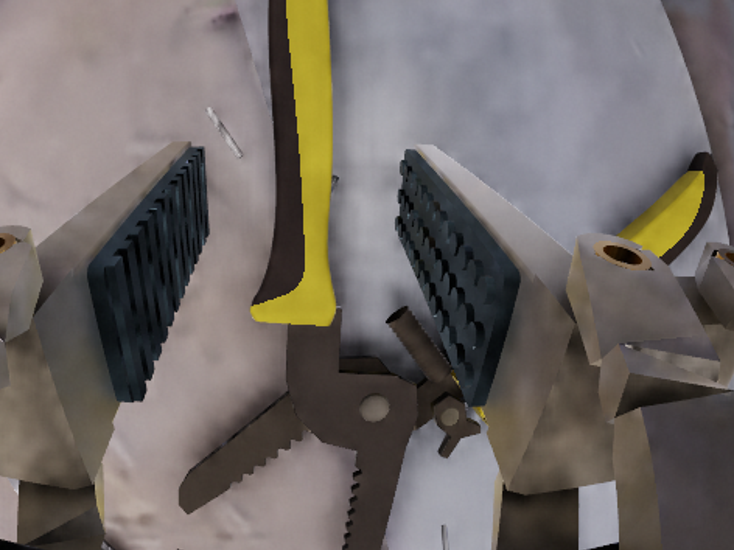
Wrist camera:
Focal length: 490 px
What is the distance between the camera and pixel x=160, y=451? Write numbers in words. One hundred twenty-three millimetres
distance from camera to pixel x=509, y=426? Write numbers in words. Fifty-one millimetres
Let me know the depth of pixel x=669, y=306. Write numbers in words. Thirty-four millimetres
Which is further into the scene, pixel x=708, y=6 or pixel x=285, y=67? Pixel x=708, y=6
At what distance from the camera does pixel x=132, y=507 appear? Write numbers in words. One hundred twenty-three millimetres
